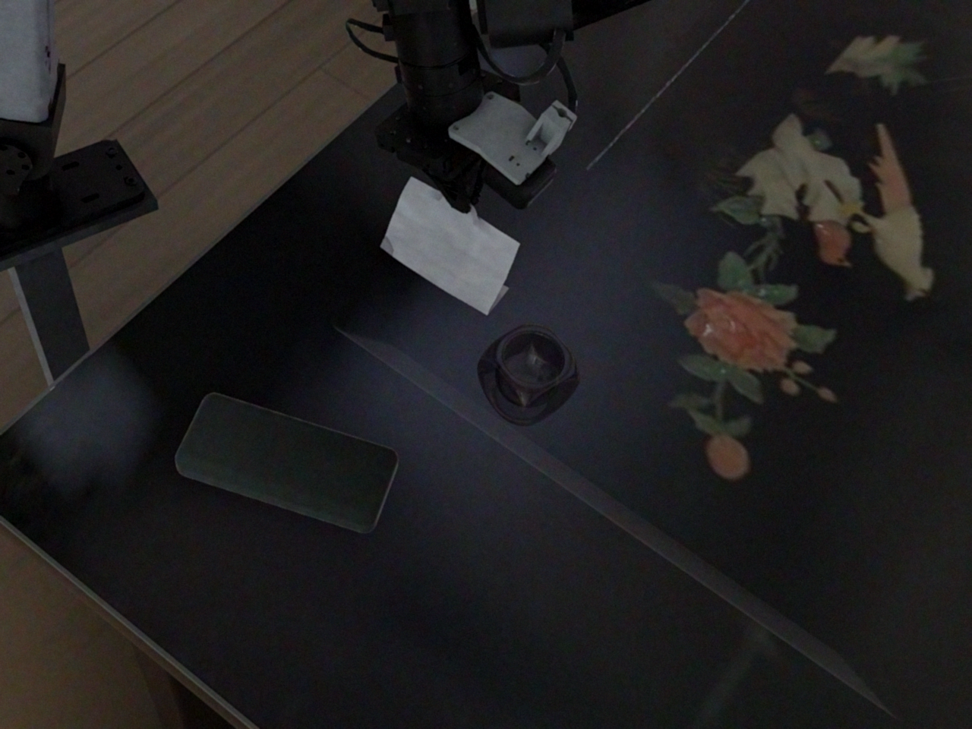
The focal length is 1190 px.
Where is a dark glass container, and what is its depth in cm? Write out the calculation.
Pixel: (535, 365)
Edges: (489, 402), (566, 345)
Size in pixels = √((566 - 489)² + (402 - 345)²) = 96 px
Real size ≈ 7.7 cm
Distance from the camera = focal length × real size / size in pixels = 1190 × 7.7 / 96 = 95.4 cm
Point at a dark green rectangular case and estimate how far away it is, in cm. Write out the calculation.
Pixel: (223, 432)
Edges: (187, 430), (387, 493)
Size in pixels = √((387 - 187)² + (493 - 430)²) = 210 px
Real size ≈ 15.5 cm
Distance from the camera = focal length × real size / size in pixels = 1190 × 15.5 / 210 = 87.8 cm
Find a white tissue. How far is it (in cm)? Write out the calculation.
Pixel: (456, 250)
Edges: (395, 210), (506, 276)
Size in pixels = √((506 - 395)² + (276 - 210)²) = 129 px
Real size ≈ 11.3 cm
Distance from the camera = focal length × real size / size in pixels = 1190 × 11.3 / 129 = 104.2 cm
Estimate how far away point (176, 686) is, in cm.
120.5
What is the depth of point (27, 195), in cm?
94.0
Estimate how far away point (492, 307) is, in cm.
100.2
